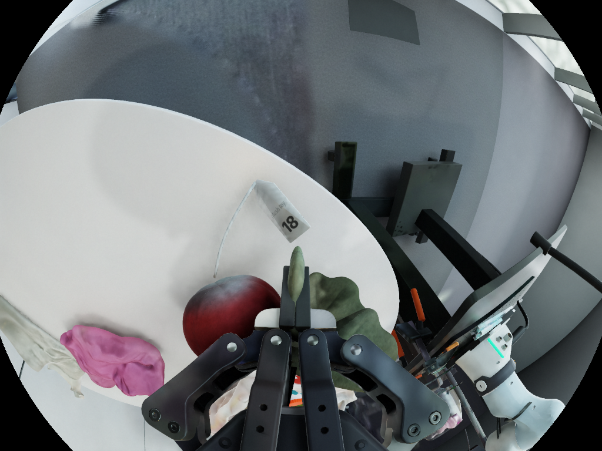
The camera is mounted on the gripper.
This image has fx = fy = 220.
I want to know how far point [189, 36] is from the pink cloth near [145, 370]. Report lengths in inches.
Estimated: 38.7 inches.

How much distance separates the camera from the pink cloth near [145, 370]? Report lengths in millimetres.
Close to 202 millimetres.

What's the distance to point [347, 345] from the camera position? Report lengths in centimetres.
Close to 8.1 centimetres.

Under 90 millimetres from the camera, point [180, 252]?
No

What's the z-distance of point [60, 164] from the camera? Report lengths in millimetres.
93 millimetres or so.

